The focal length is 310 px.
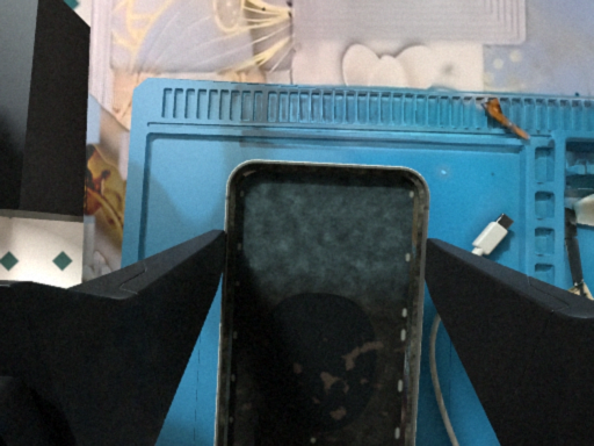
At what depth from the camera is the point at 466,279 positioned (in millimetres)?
84

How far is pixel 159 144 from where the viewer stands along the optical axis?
0.173m

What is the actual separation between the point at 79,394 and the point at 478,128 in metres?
0.192

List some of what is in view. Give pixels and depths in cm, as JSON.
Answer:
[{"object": "white charging cable", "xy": [491, 236], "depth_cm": 15.7}, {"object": "slender black strip", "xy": [569, 231], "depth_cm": 16.2}, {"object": "orange flex strip", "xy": [491, 108], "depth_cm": 16.2}]

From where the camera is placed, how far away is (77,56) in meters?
0.215

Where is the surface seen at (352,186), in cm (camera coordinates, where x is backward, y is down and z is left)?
(-11.3, -1.3, -2.0)

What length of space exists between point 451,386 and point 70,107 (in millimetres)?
294

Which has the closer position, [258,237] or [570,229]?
[258,237]

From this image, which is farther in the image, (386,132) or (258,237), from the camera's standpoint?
(386,132)

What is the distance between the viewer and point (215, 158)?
0.562 ft

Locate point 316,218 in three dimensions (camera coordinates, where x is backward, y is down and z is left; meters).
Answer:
(-0.114, -0.002, -0.007)

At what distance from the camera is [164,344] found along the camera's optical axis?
71mm

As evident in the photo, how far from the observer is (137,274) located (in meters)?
0.068

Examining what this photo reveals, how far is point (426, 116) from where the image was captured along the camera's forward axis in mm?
166

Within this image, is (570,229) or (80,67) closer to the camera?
(570,229)

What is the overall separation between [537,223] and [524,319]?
0.408ft

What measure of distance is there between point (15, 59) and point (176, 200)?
0.131 m

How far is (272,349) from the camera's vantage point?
0.115 m
